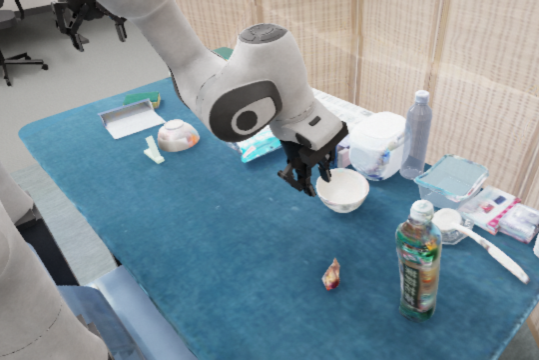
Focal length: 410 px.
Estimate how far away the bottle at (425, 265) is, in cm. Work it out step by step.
True size ≈ 6.0 cm
Edges: (399, 265), (440, 265)
Size in the image = 440 - 399 = 41 px
Depth = focal length · true size / size in the image = 410 · 6.0 / 41 = 60.0 cm
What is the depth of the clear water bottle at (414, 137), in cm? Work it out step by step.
True size ≈ 5.3 cm
Edges: (404, 136), (428, 139)
Size in the image = √((428 - 404)² + (139 - 136)²) = 24 px
Depth = focal length · true size / size in the image = 410 · 5.3 / 24 = 90.5 cm
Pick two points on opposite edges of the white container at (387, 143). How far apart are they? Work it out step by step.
True size ≈ 16.7 cm
Edges: (373, 180), (378, 113)
Size in the image = √((378 - 373)² + (180 - 113)²) = 67 px
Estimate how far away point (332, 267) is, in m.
0.757
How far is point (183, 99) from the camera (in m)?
0.654
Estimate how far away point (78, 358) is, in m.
0.582
